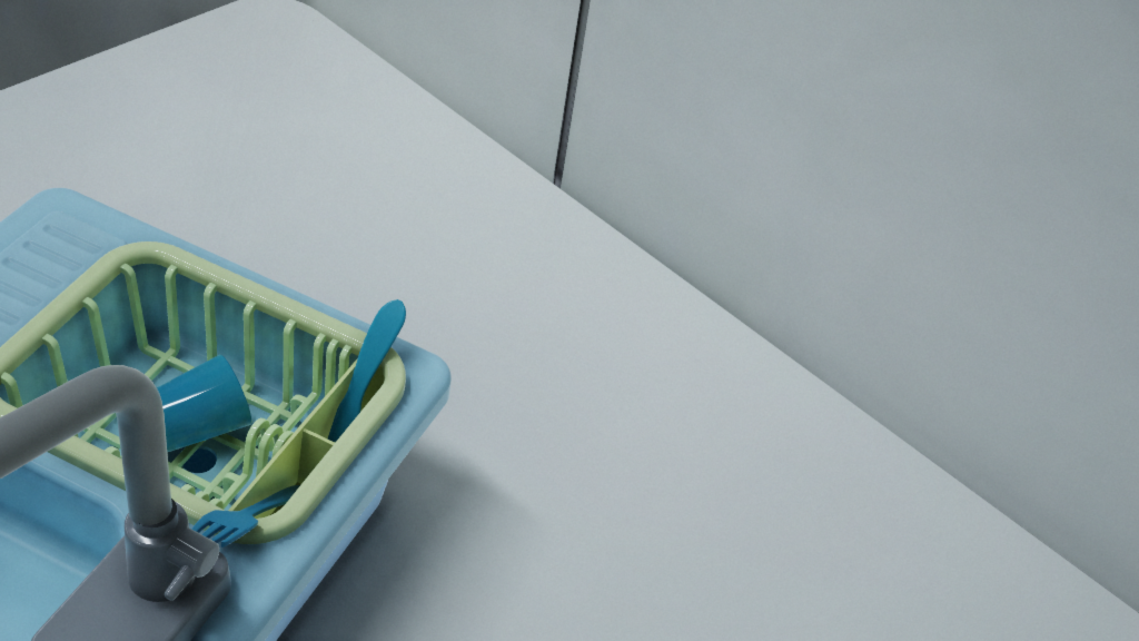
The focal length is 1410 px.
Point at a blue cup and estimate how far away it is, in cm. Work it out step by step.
Position in the image: (199, 417)
Endpoints: (188, 370), (211, 438)
Size in the image = √((211 − 188)² + (438 − 370)²) = 72 px
Real size ≈ 3.7 cm
Depth = focal length × real size ÷ size in the image = 1410 × 3.7 ÷ 72 = 72.5 cm
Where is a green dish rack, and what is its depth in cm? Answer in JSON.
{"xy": [382, 396], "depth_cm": 71.0}
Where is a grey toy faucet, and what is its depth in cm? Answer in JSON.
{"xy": [174, 580], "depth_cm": 57.7}
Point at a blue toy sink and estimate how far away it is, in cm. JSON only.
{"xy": [285, 571], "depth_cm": 64.1}
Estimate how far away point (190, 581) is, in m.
0.609
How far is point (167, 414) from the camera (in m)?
0.723
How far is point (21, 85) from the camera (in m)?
1.013
